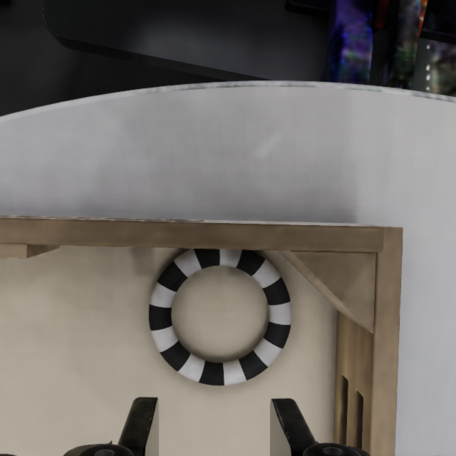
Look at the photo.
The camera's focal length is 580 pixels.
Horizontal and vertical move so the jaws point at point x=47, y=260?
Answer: 69 mm left, 37 mm up
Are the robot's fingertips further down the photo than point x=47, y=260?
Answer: yes
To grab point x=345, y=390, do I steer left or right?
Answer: right
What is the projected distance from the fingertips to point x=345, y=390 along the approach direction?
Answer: 80 mm
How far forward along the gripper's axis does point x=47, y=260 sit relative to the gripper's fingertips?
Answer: 89 mm
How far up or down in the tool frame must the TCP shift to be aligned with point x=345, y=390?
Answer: 17 mm down
